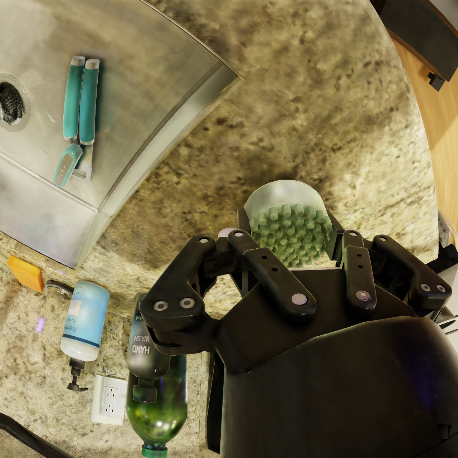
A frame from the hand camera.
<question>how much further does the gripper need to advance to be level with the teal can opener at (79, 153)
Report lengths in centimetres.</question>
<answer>The teal can opener at (79, 153): 13.2 centimetres.</answer>
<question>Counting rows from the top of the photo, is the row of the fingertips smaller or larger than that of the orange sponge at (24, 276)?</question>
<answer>The row number is smaller for the fingertips.</answer>
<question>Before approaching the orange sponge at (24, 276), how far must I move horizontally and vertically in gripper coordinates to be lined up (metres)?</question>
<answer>Shift 0.406 metres left and 0.140 metres down.</answer>
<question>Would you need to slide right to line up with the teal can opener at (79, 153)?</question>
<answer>no</answer>
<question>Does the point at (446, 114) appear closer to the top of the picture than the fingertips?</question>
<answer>Yes.</answer>
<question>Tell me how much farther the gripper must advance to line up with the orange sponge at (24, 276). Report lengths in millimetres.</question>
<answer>54 millimetres.</answer>
